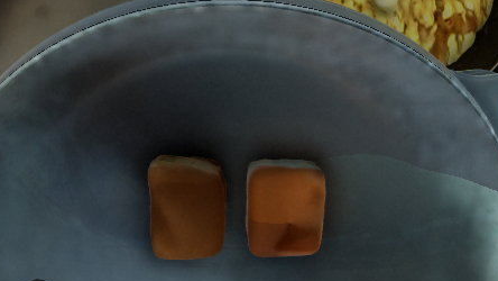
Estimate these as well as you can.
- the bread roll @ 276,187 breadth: 0.063 m.
